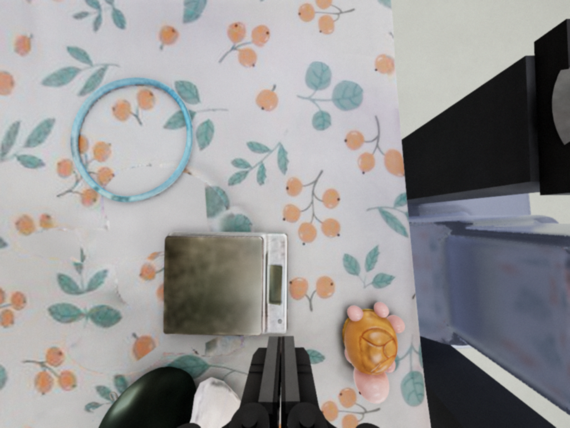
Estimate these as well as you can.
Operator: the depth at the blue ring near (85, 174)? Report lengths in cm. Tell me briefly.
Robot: From the viewpoint of this photo, the blue ring near (85, 174) is 19.2 centimeters away.
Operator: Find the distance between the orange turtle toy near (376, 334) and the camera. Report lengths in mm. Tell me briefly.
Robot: From the lens, the orange turtle toy near (376, 334) is about 165 millimeters away.
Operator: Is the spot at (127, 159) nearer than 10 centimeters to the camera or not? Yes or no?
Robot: no
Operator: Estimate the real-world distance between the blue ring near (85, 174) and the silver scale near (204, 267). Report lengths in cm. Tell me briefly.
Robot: From the blue ring near (85, 174) to the silver scale near (204, 267) it is 16.8 centimeters.
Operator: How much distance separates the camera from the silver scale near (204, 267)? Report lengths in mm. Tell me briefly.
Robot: The depth of the silver scale near (204, 267) is 177 millimeters.
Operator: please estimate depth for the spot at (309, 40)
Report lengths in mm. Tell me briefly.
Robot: The spot at (309, 40) has a depth from the camera of 197 millimeters.
